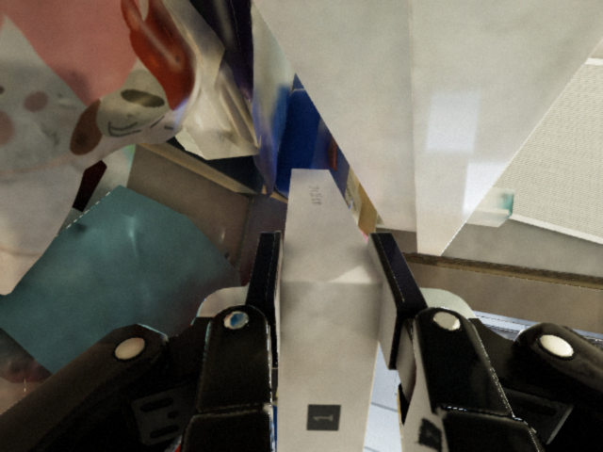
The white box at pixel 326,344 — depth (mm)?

roughly 92 mm

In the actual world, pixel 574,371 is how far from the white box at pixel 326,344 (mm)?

roughly 55 mm

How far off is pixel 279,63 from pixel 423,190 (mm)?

roughly 131 mm

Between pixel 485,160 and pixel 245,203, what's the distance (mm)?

roughly 191 mm

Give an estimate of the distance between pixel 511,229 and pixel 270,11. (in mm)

roughly 585 mm

